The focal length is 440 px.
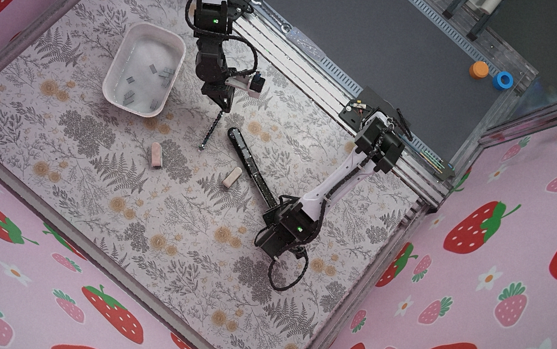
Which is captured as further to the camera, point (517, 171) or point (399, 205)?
point (399, 205)

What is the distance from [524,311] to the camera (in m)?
0.717

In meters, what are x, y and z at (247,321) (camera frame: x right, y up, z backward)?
(-0.084, -0.400, -1.197)

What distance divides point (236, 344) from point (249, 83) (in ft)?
2.255

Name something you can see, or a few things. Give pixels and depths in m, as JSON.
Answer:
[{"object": "pink mini stapler", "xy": [155, 156], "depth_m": 1.183}, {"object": "silver wrench", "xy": [255, 1], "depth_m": 1.309}, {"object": "translucent plastic pack", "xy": [299, 37], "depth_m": 1.313}, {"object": "plastic tray", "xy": [159, 40], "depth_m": 1.259}, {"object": "black stapler", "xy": [252, 165], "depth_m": 1.230}, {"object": "cream mini stapler", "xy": [230, 179], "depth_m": 1.206}]

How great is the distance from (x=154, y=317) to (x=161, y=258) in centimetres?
15.9

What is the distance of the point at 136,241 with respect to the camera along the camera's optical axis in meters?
1.180

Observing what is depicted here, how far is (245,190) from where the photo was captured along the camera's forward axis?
1.244 m

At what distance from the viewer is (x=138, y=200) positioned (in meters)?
1.195

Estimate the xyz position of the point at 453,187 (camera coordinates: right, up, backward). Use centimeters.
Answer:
(53.6, -3.8, -134.4)

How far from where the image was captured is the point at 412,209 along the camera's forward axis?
4.387ft

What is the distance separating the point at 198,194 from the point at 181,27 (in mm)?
487

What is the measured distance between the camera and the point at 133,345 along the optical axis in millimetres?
883

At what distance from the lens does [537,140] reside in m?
1.118

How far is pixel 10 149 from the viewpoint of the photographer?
1163mm

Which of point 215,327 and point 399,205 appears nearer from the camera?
point 215,327

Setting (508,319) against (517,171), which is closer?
(508,319)

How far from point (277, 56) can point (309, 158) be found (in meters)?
0.318
